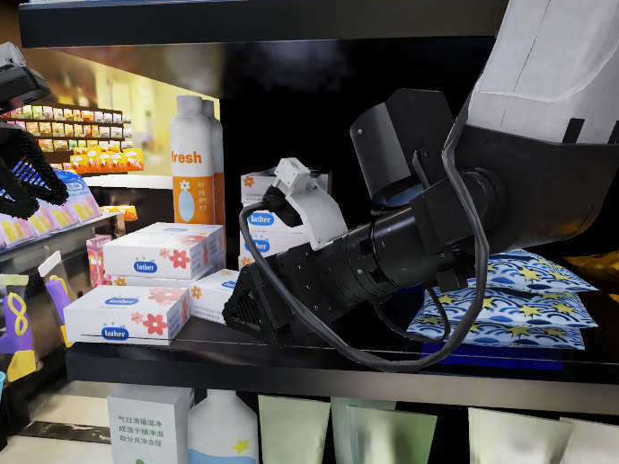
measured depth of the soap box located at <178, 252>:
41.8 centimeters
camera-to-tube located at <515, 448> distance:
36.8 centimeters
distance from the soap box located at <178, 252> to the tube located at <515, 448>:
37.8 centimeters
distance camera to the spot at pixel <154, 275>:
42.7 centimeters
the spot at pixel <547, 263> to the spot at pixel <323, 414> dist:
24.0 centimeters
depth to the spot at pixel <506, 418>:
37.0 centimeters
farther one between the spot at pixel <184, 15> and the spot at pixel <323, 414>:
the spot at pixel <323, 414>
